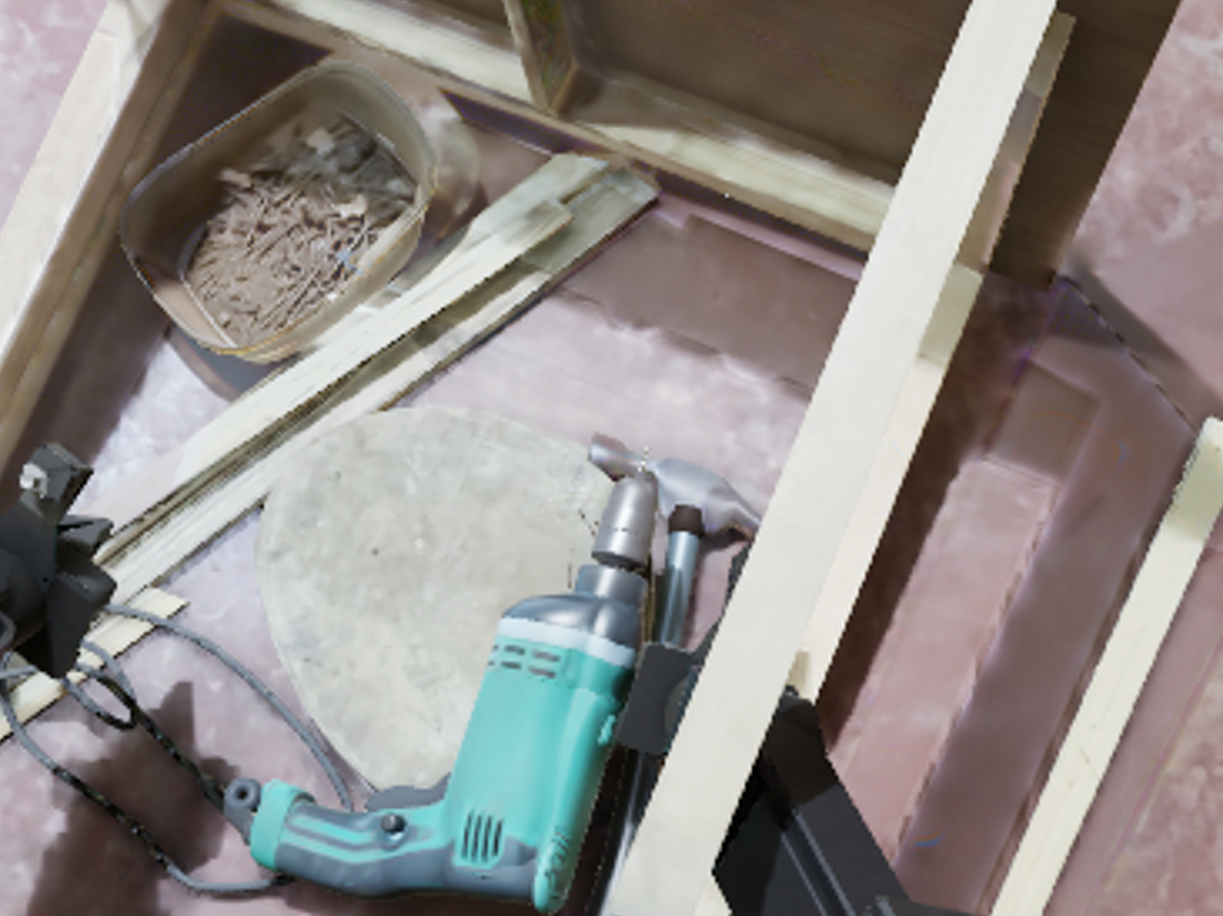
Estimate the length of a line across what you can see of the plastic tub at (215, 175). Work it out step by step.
Physical span ≈ 22.0 cm
Edges: (159, 304), (423, 127)
Span in the image = √((423 − 159)² + (304 − 127)²) = 318 px
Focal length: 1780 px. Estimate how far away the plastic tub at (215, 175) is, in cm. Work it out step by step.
Depth = focal length × physical span / span in the image = 1780 × 22.0 / 318 = 123.1 cm
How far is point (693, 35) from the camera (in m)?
1.123
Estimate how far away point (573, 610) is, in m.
1.101
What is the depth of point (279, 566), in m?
1.201
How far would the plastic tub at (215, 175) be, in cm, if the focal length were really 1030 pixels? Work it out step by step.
Depth = focal length × physical span / span in the image = 1030 × 22.0 / 318 = 71.3 cm
